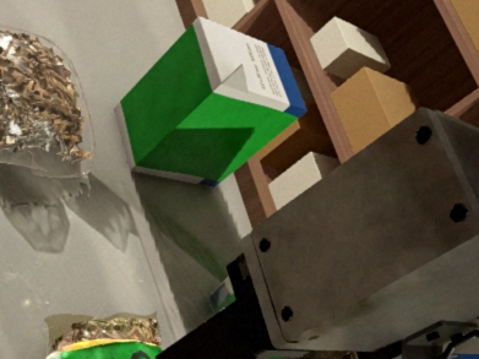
**Edge to edge, how wide is the green white carton near (216, 80)? Use a full sentence.**
The green white carton near (216, 80) has a width of 147 mm.

